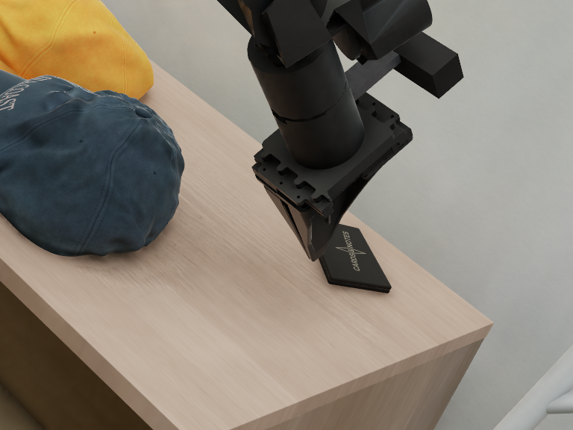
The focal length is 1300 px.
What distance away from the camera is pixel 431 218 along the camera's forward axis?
128.0 centimetres

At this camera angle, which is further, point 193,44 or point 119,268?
point 193,44

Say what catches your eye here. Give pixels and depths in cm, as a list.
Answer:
- black rectangular case (345,265): 113.6 cm
- white coat rack (545,400): 78.6 cm

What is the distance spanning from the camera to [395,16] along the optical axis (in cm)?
86.3

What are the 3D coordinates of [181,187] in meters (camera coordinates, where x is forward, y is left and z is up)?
(1.163, 0.094, 0.025)

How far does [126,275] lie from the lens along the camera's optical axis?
100.3 cm

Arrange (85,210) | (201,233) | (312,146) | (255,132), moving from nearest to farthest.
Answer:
(312,146) → (85,210) → (201,233) → (255,132)

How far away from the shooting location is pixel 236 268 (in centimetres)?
107.6

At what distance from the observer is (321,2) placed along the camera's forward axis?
0.815 meters

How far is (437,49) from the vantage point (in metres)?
0.919

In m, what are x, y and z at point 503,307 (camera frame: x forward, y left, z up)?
(1.244, -0.207, -0.089)

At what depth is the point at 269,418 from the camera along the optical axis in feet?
3.033

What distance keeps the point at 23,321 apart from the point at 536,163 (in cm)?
48.5

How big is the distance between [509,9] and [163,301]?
0.443 meters

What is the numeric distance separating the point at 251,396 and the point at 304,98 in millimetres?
220

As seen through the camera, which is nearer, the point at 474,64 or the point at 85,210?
the point at 85,210

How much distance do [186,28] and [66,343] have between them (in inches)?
23.74

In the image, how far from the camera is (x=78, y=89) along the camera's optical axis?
3.442 feet
